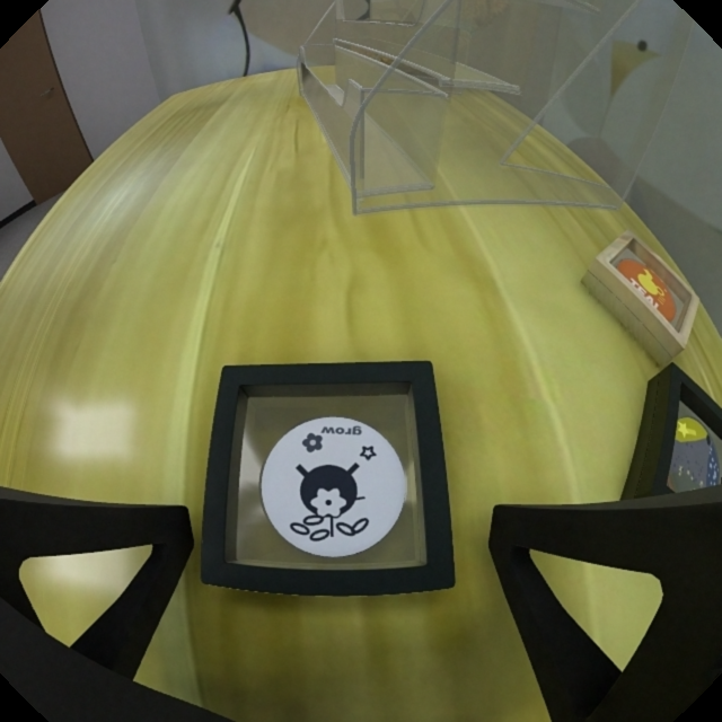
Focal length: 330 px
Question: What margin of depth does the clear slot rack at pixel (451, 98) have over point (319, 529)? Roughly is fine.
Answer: 3 centimetres

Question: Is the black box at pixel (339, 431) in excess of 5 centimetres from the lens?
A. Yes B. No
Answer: A

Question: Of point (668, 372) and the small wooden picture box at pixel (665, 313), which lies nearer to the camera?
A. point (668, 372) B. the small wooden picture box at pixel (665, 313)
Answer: A

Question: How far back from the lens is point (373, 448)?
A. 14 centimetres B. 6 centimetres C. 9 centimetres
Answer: C

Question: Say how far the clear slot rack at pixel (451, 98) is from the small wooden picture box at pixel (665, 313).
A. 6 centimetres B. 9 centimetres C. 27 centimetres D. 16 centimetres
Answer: D

